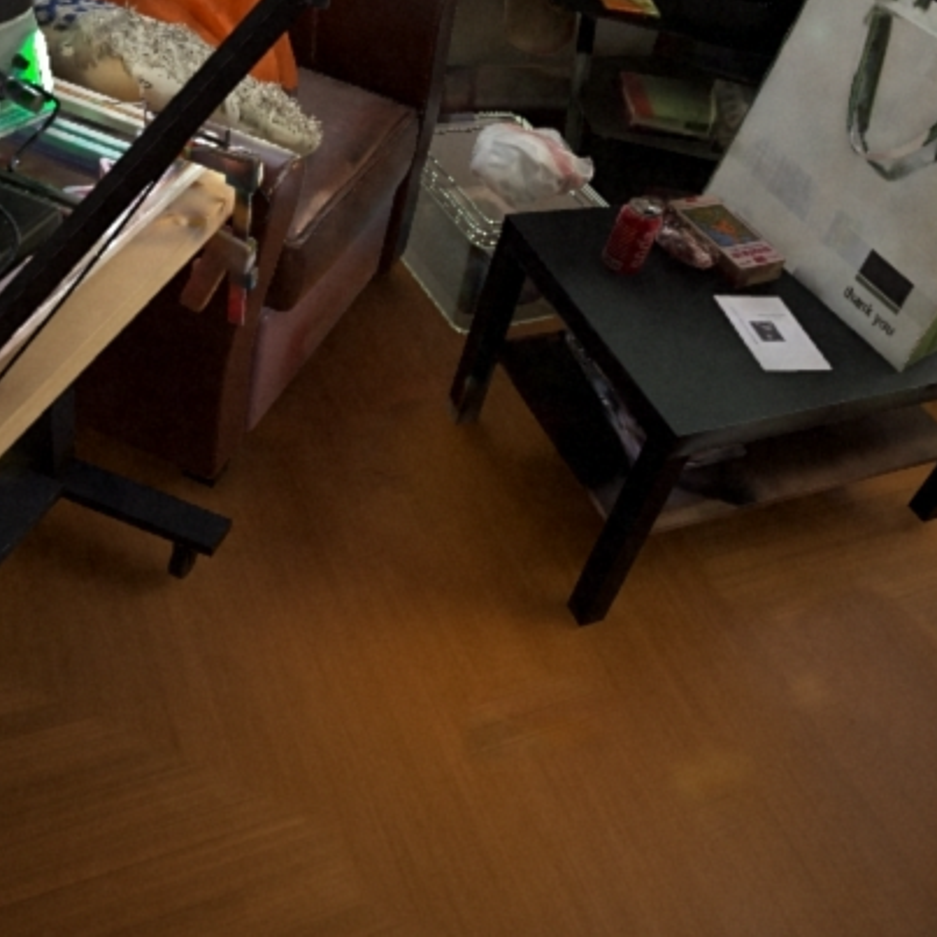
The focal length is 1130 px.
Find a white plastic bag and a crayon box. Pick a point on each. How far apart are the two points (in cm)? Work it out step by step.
White plastic bag: at (510, 175), depth ≈ 226.1 cm
Crayon box: at (754, 259), depth ≈ 194.1 cm
Difference across the image ≈ 46.4 cm
Depth difference = 226.1 - 194.1 = 32.0 cm
Total distance = √(difference across the image² + depth difference²) = √(46.4² + 32.0²) = 56.4 cm
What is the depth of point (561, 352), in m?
2.102
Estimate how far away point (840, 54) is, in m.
1.864
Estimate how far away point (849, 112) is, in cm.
184.4
